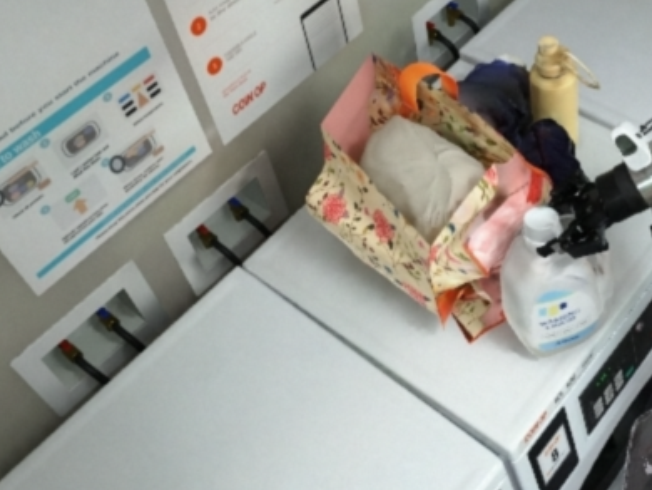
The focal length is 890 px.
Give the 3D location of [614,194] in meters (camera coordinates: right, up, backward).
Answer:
(0.400, 0.069, -1.193)

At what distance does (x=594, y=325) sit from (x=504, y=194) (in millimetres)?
290

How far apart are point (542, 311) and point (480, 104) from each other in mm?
416

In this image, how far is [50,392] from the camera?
1.759 m

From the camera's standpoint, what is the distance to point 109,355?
1.829 meters

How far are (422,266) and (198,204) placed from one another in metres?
0.560

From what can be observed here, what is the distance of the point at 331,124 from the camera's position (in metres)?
1.541

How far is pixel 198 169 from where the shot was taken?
5.740 ft

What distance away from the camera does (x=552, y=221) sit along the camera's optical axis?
1258 millimetres

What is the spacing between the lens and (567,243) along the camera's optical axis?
123.6 centimetres

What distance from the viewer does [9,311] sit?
1.595 meters

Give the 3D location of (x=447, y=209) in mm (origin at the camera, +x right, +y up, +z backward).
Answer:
(194, 56, -1400)

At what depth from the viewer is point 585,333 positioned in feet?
4.730
